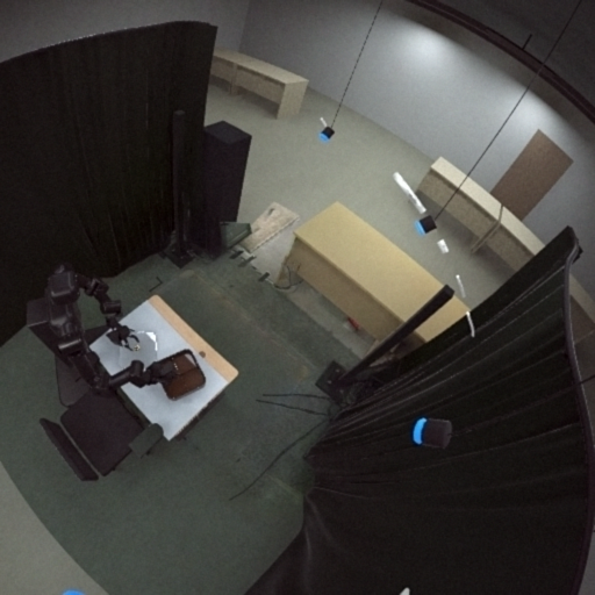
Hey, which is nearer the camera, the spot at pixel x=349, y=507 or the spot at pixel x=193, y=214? the spot at pixel x=349, y=507
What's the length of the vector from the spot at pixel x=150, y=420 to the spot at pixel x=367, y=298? 1.78 metres
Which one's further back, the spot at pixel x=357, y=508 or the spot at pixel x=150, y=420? the spot at pixel x=150, y=420
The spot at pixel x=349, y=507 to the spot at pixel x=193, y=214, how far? 2.59 metres
